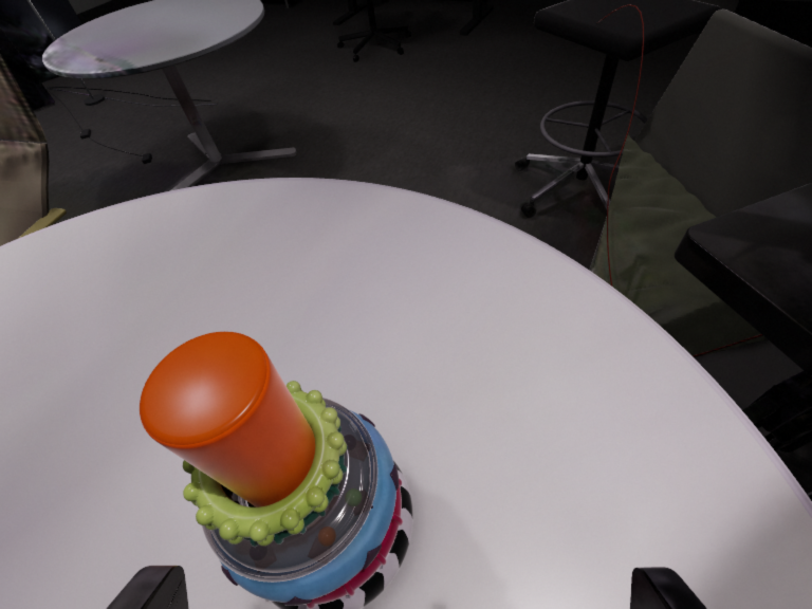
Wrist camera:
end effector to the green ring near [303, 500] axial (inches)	2.7
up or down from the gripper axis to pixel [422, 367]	down
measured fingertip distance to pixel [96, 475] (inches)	12.8
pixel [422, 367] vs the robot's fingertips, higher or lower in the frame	higher
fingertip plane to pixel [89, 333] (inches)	12.2
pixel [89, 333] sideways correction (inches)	left: 11.8
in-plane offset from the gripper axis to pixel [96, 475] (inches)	left: 9.0, down: 3.9
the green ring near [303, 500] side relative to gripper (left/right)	left
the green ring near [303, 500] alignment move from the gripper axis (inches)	left: 1.6, down: 1.1
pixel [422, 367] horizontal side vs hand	right
